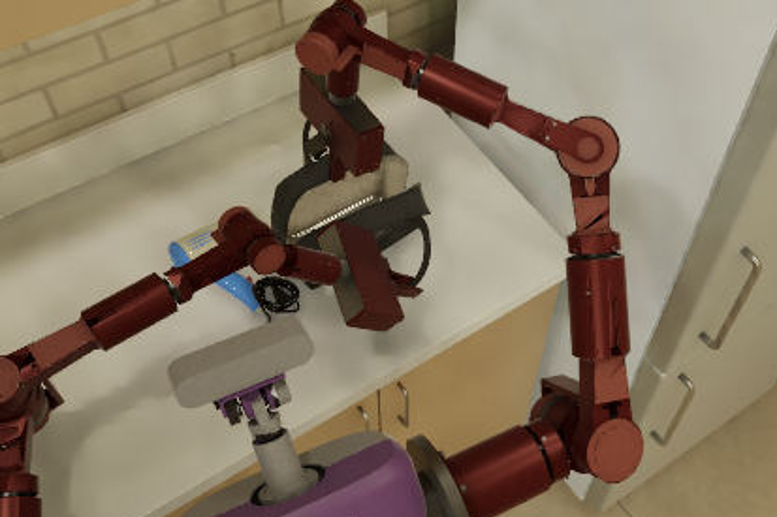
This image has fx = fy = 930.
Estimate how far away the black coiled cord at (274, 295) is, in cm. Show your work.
Real span ≈ 7.3 cm
Endpoints: (255, 295), (299, 295)
Span in pixels = 299 - 255 = 44 px
Depth = focal length · real span / span in pixels = 930 · 7.3 / 44 = 154.3 cm
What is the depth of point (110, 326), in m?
1.159
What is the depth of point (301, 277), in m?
1.283
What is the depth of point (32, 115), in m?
1.518
